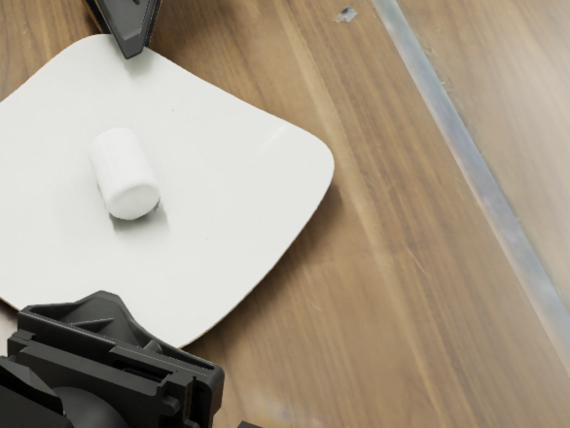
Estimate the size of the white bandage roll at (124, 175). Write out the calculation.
Real span ≈ 5.5 cm
Edge pixels: (107, 130), (140, 216)
Span in pixels = √((140 − 107)² + (216 − 130)²) = 92 px
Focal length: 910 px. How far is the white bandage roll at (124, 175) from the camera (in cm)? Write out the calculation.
Depth = focal length × real span / span in pixels = 910 × 5.5 / 92 = 54.4 cm
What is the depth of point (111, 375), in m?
0.380
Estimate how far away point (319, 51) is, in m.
0.651
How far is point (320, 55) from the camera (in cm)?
64.8
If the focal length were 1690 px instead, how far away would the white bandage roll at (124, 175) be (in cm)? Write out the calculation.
Depth = focal length × real span / span in pixels = 1690 × 5.5 / 92 = 101.0 cm
